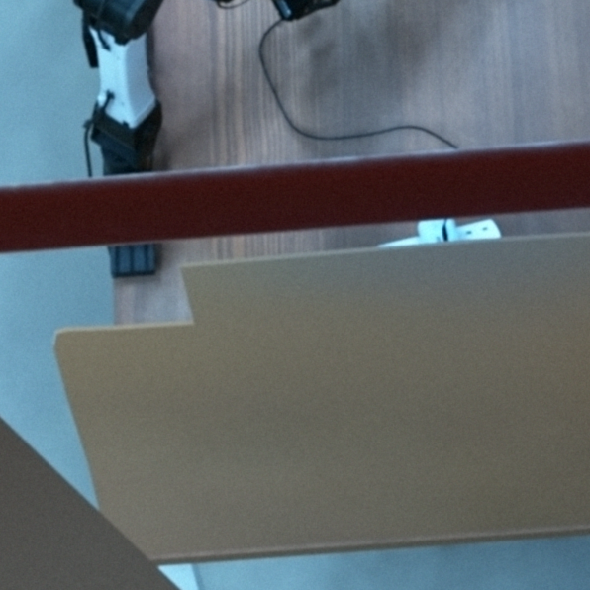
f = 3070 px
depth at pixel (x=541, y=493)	3.88 m.
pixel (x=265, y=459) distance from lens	3.75 m.
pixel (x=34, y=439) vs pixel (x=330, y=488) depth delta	1.07 m.
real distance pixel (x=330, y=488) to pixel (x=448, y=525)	0.21 m.
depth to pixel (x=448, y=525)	3.96 m.
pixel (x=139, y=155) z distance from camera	4.13 m.
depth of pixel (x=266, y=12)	4.37 m.
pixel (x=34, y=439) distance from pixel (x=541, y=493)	1.26 m.
